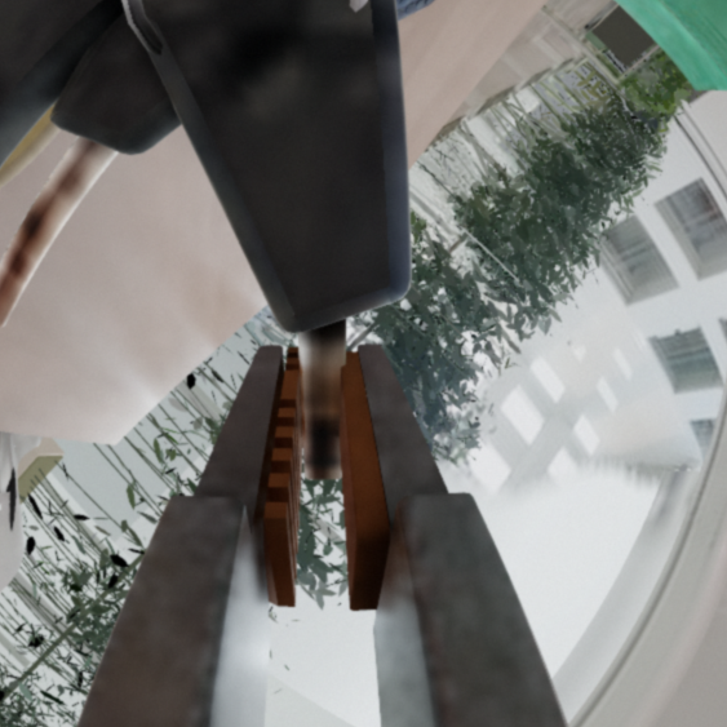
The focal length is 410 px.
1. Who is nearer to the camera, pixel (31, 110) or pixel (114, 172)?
Pixel (31, 110) is closer.
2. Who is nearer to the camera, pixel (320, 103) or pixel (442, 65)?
Pixel (320, 103) is closer.
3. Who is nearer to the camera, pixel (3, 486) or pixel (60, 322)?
Pixel (60, 322) is closer.
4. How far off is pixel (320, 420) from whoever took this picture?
67 mm from the camera.
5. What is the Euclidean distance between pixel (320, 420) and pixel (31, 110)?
About 69 mm apart.
